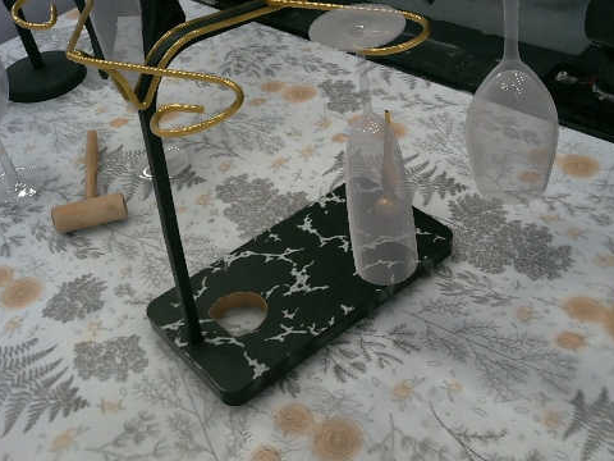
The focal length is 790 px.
Estimate the distance between the camera and the champagne flute near (376, 150). Answer: 55.0 centimeters.
Estimate the distance between the camera and the surface at (237, 54). Answer: 108.7 centimeters.
Estimate the distance between the camera and the wine glass rack near (328, 295). Answer: 69.2 centimeters.
Estimate the distance between the camera and the wooden mallet near (101, 205). Answer: 82.3 centimeters.
Estimate the distance between the camera and the surface at (182, 430). Answer: 62.9 centimeters.
Estimate the distance between the camera and the surface at (448, 436). Answer: 59.2 centimeters.
Quick one: depth of the surface at (475, 299)? Answer: I'd say 69.2 centimeters.
Given the surface at (302, 165) and the surface at (422, 391), return the one farther from the camera. Answer: The surface at (302, 165).
